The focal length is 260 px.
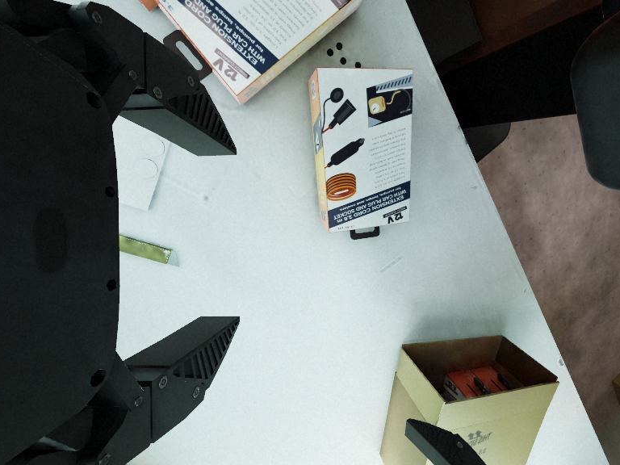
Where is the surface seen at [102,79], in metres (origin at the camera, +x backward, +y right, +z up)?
(-0.095, -0.067, 0.051)

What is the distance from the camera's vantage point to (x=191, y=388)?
0.430ft

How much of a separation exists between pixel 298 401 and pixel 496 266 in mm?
394

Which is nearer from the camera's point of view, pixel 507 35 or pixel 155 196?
pixel 155 196

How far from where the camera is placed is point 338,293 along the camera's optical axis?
14.59 inches

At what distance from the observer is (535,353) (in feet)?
1.595

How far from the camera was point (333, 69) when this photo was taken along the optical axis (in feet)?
0.801

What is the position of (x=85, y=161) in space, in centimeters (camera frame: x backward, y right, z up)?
(-6.9, -5.2, 1.7)

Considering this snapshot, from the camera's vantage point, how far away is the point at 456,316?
1.379 feet

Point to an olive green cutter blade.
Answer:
(165, 257)

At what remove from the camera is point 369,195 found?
0.929 feet

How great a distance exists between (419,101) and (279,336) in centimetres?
36.5

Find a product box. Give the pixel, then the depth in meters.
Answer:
(363, 130), 0.263 meters

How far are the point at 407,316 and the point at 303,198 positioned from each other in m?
0.257

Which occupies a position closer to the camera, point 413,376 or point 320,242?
point 320,242

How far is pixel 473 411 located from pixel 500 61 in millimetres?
589

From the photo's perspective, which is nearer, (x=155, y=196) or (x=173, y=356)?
(x=173, y=356)

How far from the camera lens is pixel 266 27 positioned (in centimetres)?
22.8

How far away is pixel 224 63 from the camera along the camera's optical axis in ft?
0.761
